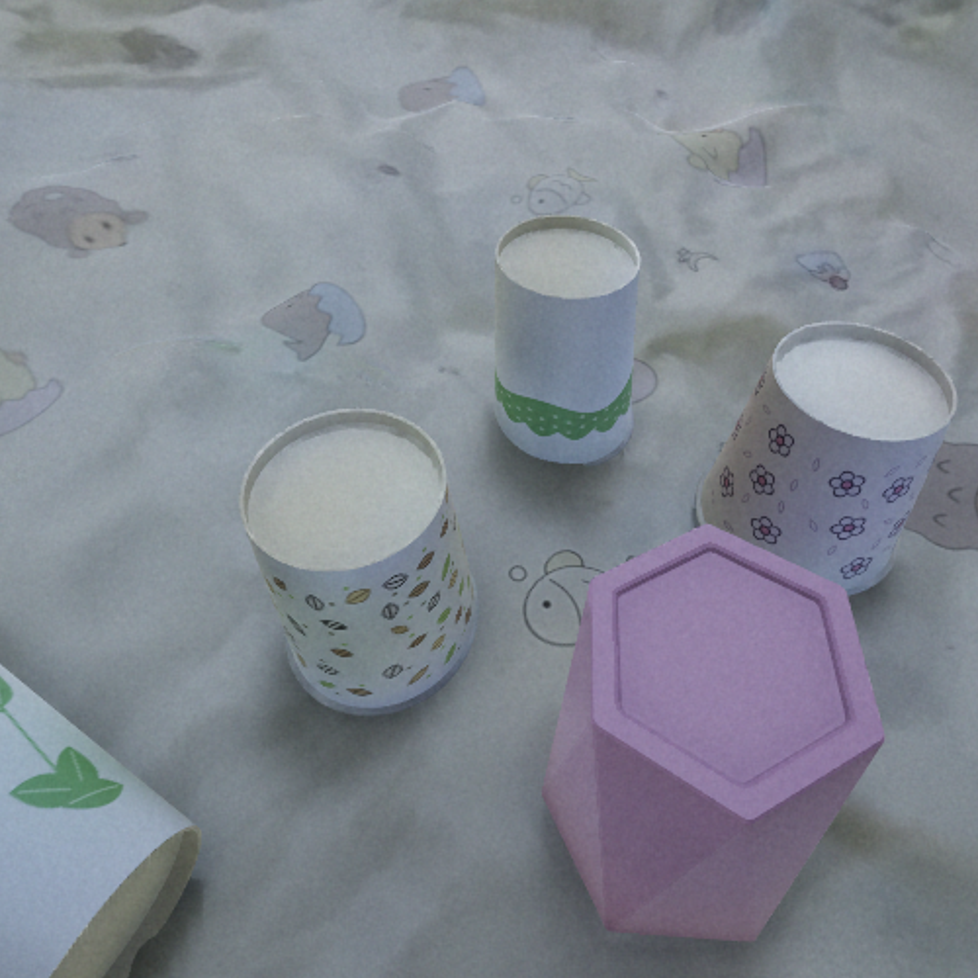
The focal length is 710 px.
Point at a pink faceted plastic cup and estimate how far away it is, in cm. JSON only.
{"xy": [679, 707], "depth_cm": 12.1}
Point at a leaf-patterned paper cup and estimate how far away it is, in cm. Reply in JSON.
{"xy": [358, 613], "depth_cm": 18.2}
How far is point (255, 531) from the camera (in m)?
0.18
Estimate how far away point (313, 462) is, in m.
0.20
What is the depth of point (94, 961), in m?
0.16
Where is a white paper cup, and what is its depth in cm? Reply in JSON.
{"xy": [562, 308], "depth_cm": 23.1}
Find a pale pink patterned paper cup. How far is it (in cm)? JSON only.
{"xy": [861, 468], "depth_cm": 20.6}
